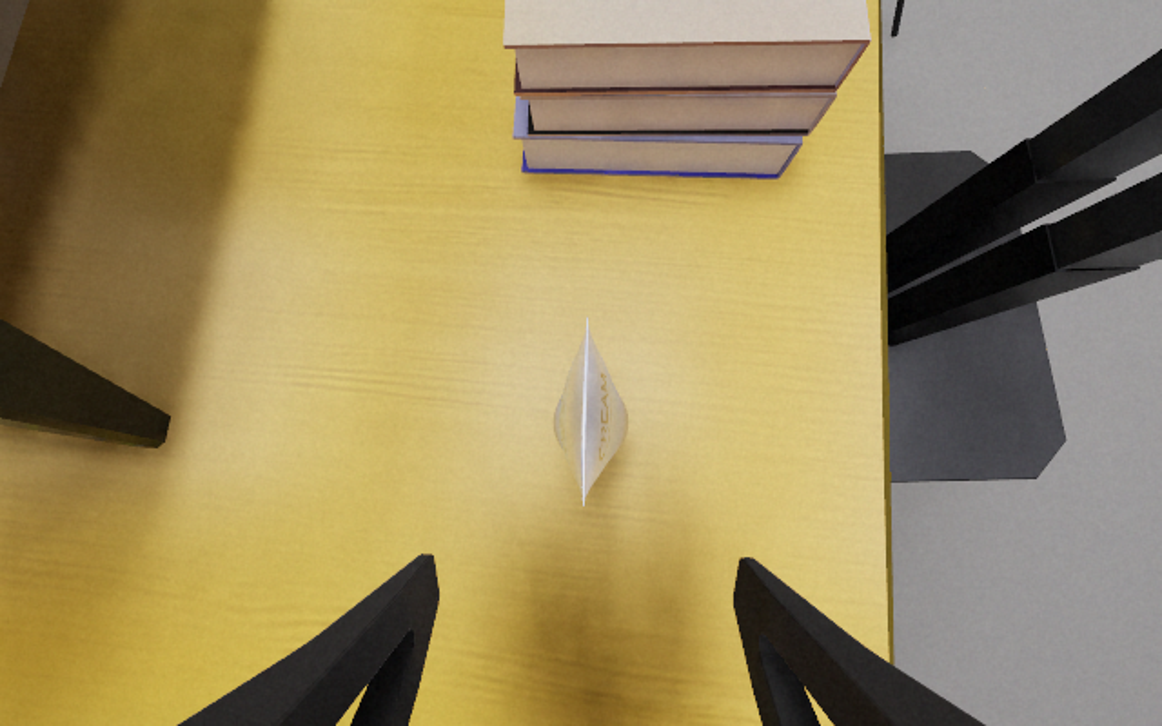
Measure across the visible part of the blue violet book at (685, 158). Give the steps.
Real span ≈ 16.9 cm
Endpoints: (514, 134), (784, 172)
Span in the image = sqrt((784 - 514)^2 + (172 - 134)^2) = 273 px
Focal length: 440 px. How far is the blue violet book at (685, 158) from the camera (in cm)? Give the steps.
Depth = focal length * real span / span in the image = 440 * 16.9 / 273 = 27.2 cm
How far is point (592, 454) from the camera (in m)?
0.133
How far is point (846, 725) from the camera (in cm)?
6.0
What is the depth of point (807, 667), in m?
0.070
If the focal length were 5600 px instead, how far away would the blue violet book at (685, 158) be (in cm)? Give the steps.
Depth = focal length * real span / span in the image = 5600 * 16.9 / 273 = 346.7 cm
